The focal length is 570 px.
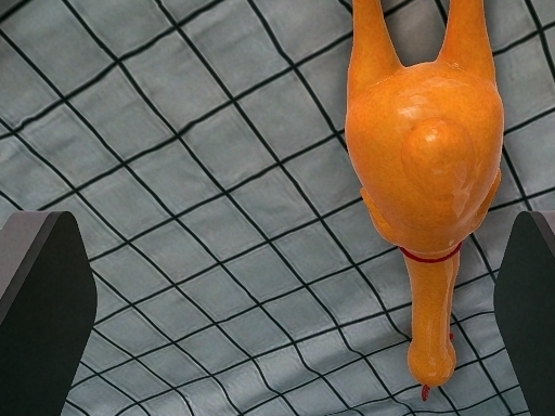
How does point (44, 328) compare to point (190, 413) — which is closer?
point (44, 328)

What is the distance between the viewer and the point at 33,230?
0.08 meters

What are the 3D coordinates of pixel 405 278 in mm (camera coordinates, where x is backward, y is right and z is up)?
(-387, 88, -48)

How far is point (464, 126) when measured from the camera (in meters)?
0.25

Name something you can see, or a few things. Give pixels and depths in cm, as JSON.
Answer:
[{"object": "rubber chicken", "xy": [420, 182], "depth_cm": 25.7}]

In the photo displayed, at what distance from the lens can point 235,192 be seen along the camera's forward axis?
0.34m

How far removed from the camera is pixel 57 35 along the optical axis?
28.8cm

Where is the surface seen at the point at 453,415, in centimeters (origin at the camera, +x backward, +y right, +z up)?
(-47.7, 14.8, -17.5)

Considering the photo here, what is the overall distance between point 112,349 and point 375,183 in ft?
0.86

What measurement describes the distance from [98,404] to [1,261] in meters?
0.45

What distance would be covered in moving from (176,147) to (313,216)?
0.309ft

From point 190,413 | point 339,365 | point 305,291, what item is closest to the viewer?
point 305,291

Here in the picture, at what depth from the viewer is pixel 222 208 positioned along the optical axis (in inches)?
13.90

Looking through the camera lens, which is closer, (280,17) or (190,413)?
(280,17)

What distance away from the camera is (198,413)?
1.562 ft

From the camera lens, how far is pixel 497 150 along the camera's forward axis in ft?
0.88

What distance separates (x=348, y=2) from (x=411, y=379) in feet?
0.99

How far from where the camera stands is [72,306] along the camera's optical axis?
8.3 cm
